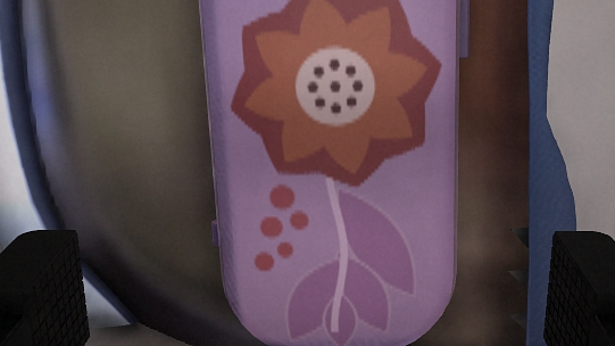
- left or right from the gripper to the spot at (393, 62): right
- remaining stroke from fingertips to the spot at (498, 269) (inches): 6.1
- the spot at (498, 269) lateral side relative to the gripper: right
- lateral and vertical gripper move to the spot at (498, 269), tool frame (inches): right by 2.4, down by 3.0
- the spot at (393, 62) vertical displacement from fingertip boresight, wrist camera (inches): up by 0.4
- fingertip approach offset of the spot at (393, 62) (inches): 4.8
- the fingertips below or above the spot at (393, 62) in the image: below
